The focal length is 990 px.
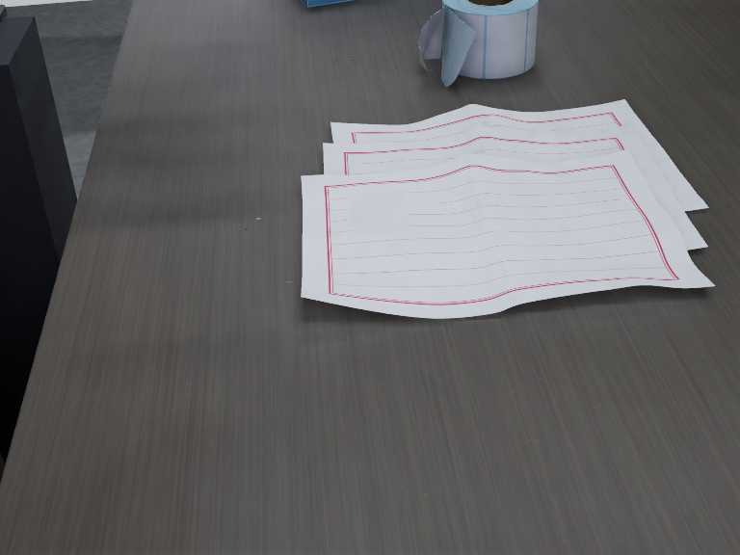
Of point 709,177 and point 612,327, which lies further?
point 709,177

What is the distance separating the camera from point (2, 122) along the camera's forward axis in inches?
39.92

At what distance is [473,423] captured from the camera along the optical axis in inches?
20.85

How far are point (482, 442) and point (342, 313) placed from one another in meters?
0.139

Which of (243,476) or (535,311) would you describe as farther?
(535,311)

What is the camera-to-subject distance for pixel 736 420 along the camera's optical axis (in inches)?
20.63

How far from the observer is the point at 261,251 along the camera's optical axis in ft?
2.225

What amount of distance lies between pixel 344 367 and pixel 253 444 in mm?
77

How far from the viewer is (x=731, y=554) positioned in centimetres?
45.2

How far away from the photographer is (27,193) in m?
1.061

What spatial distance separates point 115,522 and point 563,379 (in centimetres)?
25.2

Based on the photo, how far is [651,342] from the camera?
22.86 inches

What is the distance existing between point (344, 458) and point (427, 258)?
18.1cm

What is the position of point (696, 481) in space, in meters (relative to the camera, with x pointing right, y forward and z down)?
(0.161, 0.490, 0.101)

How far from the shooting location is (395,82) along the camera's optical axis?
0.905m

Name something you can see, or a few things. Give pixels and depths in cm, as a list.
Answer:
- white document sheet (541, 236): 66.6 cm
- loose label (427, 39): 91.0 cm

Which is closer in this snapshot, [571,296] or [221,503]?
[221,503]

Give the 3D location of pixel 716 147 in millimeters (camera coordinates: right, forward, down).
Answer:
(272, 778, -102)
